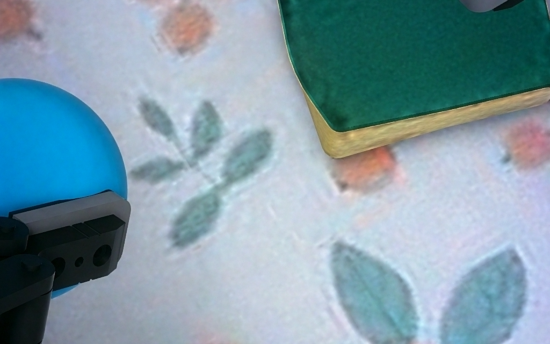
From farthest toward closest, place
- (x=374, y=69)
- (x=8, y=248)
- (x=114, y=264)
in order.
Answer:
(x=374, y=69), (x=114, y=264), (x=8, y=248)

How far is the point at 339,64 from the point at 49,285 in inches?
9.74

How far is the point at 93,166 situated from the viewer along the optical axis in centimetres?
47.9

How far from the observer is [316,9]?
2.178ft

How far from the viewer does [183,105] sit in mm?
686

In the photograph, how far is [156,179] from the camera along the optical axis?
26.71 inches

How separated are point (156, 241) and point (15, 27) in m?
0.102

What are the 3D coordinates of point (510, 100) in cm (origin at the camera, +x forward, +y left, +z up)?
(66.2, -8.7, 2.6)

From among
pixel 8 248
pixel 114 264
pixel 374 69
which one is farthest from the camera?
pixel 374 69

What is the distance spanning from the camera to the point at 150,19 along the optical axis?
2.282 feet

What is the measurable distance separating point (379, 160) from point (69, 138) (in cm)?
22.4

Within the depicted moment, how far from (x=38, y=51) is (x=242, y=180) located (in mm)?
95

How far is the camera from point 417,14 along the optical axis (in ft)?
2.174

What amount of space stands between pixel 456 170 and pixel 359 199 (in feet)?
0.126

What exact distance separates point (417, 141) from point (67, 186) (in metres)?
0.236

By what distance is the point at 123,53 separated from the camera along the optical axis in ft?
2.270

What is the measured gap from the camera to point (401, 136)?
2.212ft

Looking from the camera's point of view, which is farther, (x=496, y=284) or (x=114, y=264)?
(x=496, y=284)

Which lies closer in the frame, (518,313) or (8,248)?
(8,248)

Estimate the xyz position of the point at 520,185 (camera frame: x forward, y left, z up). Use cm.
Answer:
(67.5, -9.2, -0.5)

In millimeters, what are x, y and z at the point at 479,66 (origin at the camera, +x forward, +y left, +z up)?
(656, -75, 38)

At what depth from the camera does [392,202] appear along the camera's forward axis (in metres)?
0.674

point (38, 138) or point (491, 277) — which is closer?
point (38, 138)
